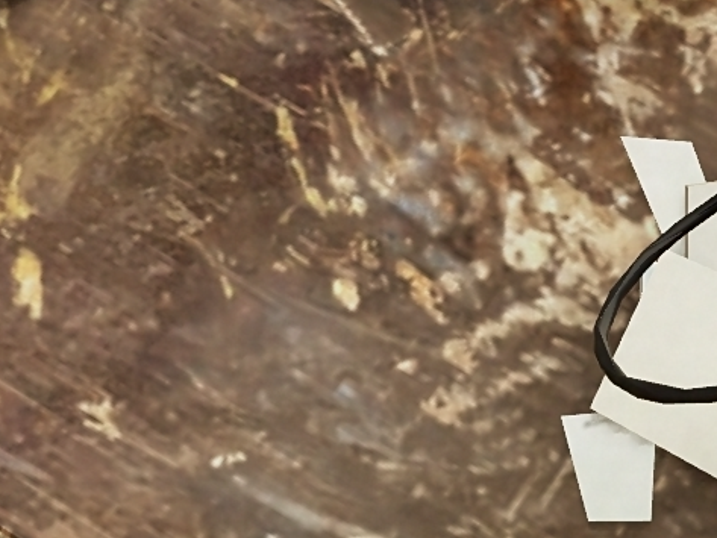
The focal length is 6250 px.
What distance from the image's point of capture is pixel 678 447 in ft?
7.55

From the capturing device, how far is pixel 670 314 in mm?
2326

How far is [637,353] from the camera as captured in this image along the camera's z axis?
7.601 ft

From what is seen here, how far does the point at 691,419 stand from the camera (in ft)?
7.57

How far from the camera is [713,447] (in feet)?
7.56

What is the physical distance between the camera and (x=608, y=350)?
2092 mm

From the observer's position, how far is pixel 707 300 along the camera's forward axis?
2.33m
